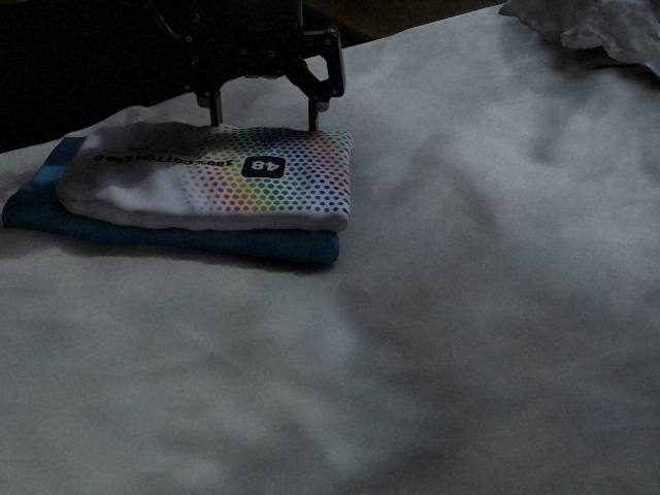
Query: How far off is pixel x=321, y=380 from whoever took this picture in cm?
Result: 60.4
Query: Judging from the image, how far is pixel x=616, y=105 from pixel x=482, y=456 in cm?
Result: 47.3
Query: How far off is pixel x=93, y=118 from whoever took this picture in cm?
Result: 236.4
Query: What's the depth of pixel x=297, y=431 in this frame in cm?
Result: 56.8
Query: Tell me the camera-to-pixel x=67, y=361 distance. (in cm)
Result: 60.3
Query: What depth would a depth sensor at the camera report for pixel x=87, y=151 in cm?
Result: 77.8
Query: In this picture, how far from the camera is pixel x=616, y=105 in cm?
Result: 87.8
